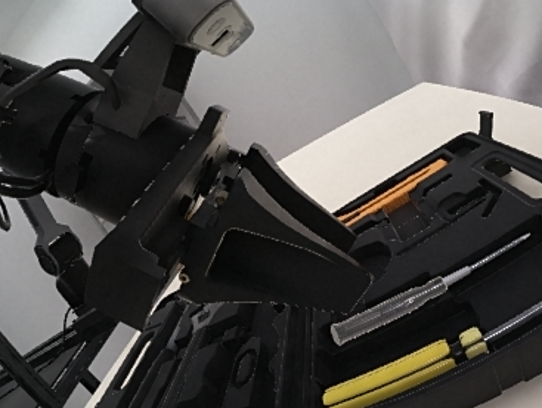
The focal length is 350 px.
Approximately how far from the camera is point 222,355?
0.859ft

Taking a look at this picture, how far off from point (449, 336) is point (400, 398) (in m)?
0.06

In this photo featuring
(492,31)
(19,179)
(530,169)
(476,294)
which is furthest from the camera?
(492,31)

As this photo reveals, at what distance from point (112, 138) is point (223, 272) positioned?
0.07 m

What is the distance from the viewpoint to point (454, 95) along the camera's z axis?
63.9cm

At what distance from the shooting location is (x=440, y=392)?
12.6cm

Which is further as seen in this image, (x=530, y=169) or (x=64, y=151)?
(x=530, y=169)

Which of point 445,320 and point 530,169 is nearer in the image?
point 445,320

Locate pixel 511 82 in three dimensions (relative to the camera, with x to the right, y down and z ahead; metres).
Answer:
(0.629, -0.333, 0.744)

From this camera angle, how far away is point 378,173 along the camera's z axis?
1.620 ft

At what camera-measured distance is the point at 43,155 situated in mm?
130

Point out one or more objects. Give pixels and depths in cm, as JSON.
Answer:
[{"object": "orange utility knife", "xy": [396, 200], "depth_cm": 33.2}, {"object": "clear handled screwdriver", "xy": [343, 328], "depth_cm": 20.6}]

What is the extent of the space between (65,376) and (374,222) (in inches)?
25.13

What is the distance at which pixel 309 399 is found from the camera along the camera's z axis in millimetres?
169

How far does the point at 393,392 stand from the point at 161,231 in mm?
130

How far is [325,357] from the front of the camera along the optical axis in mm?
204

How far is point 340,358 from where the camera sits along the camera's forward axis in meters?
0.20

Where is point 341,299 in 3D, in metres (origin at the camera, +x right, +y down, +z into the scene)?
(0.031, 0.040, 0.145)
